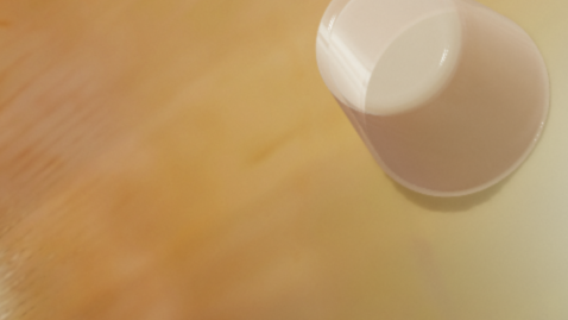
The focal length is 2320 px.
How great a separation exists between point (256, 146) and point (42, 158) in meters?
0.12

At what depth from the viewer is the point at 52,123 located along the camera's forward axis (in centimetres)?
120.5

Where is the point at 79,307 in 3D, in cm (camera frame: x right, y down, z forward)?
(-10.4, 7.5, 117.2)

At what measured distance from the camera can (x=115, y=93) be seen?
1195 millimetres

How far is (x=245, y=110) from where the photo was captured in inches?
45.90

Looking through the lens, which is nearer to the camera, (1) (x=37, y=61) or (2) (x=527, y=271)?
(2) (x=527, y=271)

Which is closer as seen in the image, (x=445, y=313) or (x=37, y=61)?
(x=445, y=313)

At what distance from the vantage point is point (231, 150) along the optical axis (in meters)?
1.16

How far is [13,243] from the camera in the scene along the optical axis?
1195 millimetres

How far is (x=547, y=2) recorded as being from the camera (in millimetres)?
1121

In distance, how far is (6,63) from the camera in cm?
122.4

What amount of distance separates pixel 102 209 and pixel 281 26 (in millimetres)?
130

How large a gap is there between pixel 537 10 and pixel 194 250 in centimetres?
20.8

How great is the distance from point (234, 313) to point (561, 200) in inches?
6.74

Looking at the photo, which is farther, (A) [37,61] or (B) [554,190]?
(A) [37,61]

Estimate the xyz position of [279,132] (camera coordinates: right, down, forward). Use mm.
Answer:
(-2, -14, 1156)

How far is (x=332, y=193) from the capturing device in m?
1.14
